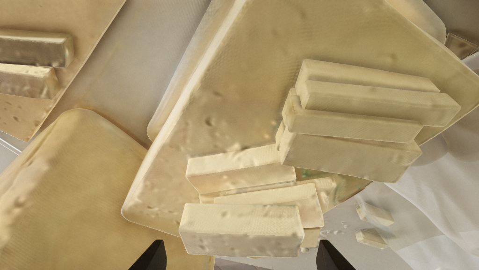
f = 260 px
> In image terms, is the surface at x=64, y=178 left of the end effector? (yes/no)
yes
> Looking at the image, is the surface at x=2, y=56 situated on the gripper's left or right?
That's left.
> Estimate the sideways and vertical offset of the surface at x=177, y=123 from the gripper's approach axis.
The alignment correction needed for the surface at x=177, y=123 in gripper coordinates is 2.8 cm left and 4.5 cm up.
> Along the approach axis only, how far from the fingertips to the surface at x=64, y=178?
Looks like 5.5 cm.
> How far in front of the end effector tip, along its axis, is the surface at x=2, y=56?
Something like 8.2 cm.
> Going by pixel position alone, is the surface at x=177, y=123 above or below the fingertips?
In the camera image, the surface at x=177, y=123 is above the fingertips.
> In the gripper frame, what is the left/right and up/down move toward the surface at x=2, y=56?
It's 14.0 cm left and 6.3 cm up in the gripper's frame.
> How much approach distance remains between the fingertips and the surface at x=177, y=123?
2.9 cm in the pointing direction.
